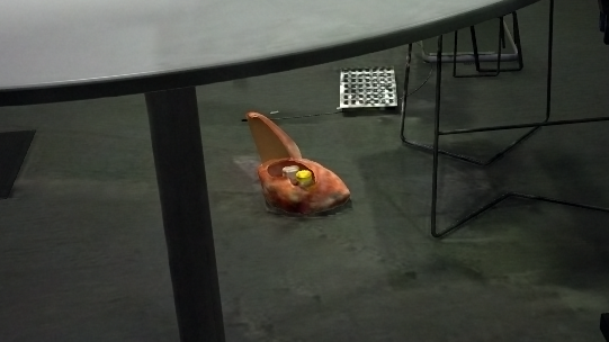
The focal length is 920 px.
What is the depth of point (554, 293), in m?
2.044
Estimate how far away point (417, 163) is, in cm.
261.4
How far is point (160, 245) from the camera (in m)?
2.257
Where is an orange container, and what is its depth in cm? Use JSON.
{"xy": [336, 194], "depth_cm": 236.3}
